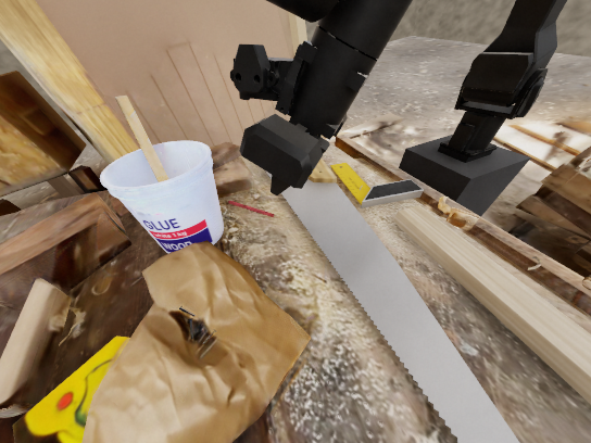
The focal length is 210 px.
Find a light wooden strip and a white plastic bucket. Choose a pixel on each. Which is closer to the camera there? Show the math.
Light wooden strip: pixel (557, 352), depth ≈ 16.1 cm
White plastic bucket: pixel (192, 192), depth ≈ 22.9 cm
Comparison: 16.1 < 22.9
Closer: light wooden strip
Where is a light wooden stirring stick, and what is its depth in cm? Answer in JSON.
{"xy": [131, 114], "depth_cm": 26.0}
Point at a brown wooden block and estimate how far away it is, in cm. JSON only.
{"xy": [68, 233], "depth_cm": 25.9}
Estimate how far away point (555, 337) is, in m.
0.166
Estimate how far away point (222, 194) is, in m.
0.375
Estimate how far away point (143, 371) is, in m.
0.157
